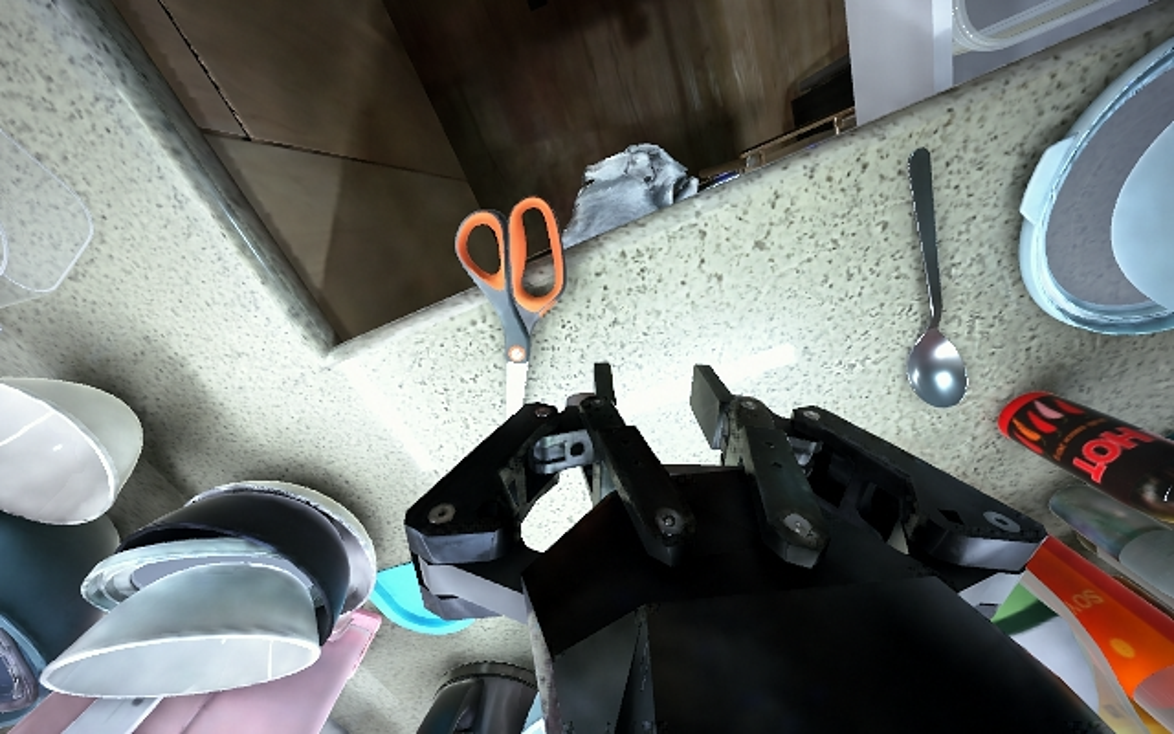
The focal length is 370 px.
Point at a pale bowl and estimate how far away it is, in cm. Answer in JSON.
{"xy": [180, 615], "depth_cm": 24.3}
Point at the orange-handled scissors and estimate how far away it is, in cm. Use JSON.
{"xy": [521, 307], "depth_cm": 26.7}
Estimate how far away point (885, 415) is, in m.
0.313
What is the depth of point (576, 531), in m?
0.082
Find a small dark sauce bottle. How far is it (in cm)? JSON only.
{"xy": [1147, 478], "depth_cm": 22.6}
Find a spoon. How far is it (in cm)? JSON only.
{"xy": [941, 389], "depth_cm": 29.0}
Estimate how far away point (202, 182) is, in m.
0.254
